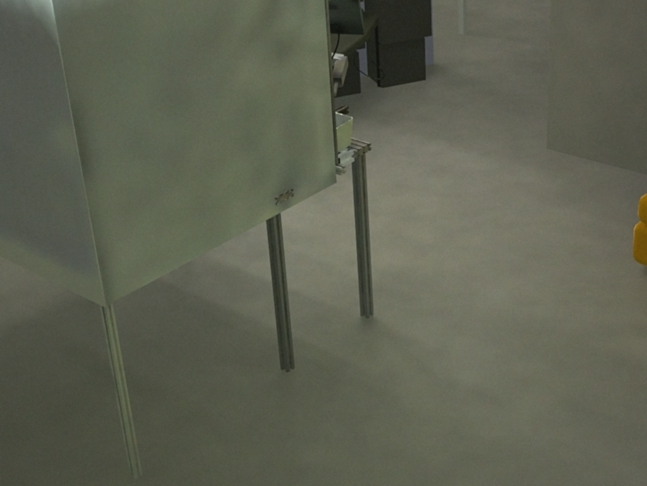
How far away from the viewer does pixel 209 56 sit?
365.5cm

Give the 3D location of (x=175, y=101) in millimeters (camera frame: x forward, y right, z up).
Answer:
(3600, -456, 434)

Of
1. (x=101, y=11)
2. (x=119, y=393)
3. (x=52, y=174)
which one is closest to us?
(x=101, y=11)

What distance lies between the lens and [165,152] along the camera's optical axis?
11.896 ft

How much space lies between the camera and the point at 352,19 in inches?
160.53

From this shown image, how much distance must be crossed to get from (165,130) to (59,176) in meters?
0.353

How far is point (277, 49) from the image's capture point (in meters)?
3.873

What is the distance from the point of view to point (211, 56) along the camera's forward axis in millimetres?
3660

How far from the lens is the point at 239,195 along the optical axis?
3.932m

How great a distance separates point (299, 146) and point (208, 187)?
43.6cm

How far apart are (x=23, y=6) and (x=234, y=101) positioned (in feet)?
2.592

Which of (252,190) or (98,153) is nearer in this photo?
(98,153)

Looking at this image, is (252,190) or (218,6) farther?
(252,190)

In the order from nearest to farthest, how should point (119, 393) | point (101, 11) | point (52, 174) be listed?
point (101, 11), point (52, 174), point (119, 393)

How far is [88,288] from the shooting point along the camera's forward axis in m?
3.634

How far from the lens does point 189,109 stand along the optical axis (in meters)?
3.652

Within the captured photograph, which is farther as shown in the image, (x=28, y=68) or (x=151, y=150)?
(x=151, y=150)

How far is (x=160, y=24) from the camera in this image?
11.389 ft

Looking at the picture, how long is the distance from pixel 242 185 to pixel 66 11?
0.947 m

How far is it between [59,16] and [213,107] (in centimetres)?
67.2

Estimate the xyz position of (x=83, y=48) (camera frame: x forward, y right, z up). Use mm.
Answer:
(3286, -675, 545)

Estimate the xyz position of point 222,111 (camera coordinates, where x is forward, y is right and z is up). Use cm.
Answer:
(376.2, -32.6, 42.1)

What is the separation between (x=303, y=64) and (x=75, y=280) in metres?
1.063
